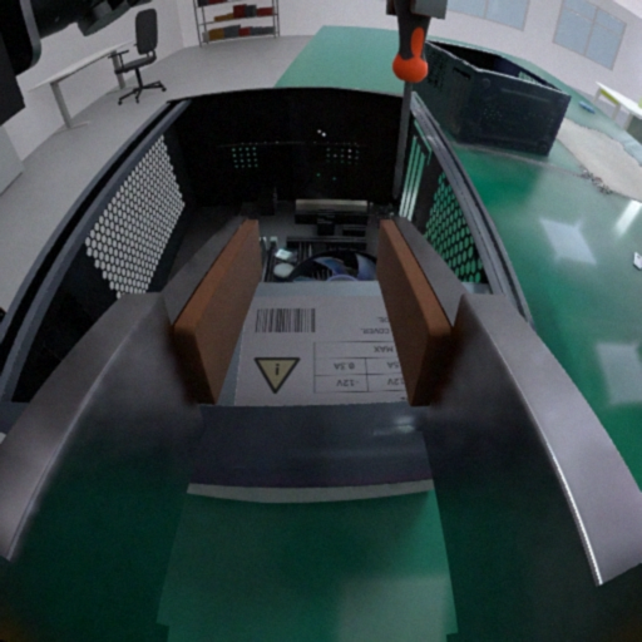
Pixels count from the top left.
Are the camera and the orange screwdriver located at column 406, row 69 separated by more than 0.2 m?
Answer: No.
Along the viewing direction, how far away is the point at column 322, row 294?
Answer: Approximately 0.149 m.
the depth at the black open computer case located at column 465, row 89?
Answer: Approximately 0.479 m.
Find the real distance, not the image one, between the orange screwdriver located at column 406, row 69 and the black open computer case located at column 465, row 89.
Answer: Approximately 0.515 m.
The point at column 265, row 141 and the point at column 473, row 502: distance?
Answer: Approximately 0.398 m.
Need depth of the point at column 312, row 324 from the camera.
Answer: Approximately 0.140 m.
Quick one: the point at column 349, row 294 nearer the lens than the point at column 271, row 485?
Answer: No.
